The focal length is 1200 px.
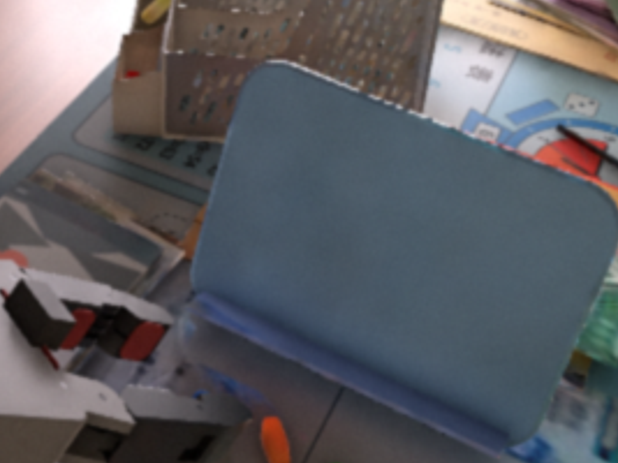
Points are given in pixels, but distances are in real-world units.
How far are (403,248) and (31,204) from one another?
34.7 cm

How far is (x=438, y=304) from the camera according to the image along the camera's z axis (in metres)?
0.92

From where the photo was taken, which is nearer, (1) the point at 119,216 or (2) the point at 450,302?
(2) the point at 450,302

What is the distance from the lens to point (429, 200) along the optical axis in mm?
899

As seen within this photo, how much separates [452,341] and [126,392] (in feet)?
0.90

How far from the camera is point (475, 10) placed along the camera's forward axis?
55.22 inches

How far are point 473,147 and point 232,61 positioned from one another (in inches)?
12.61

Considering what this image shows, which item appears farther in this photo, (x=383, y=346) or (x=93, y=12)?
(x=93, y=12)

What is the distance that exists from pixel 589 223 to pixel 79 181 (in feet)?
1.57

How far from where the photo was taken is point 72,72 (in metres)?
2.49

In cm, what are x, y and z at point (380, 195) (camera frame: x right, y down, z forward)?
(5.4, -2.7, 91.4)

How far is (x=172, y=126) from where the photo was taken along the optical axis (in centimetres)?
116.6

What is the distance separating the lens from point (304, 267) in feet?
3.14

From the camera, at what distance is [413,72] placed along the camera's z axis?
1120 mm

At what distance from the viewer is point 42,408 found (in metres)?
0.68

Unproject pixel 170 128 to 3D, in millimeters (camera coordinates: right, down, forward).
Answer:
(-135, -100, 1168)

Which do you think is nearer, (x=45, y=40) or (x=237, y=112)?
(x=237, y=112)
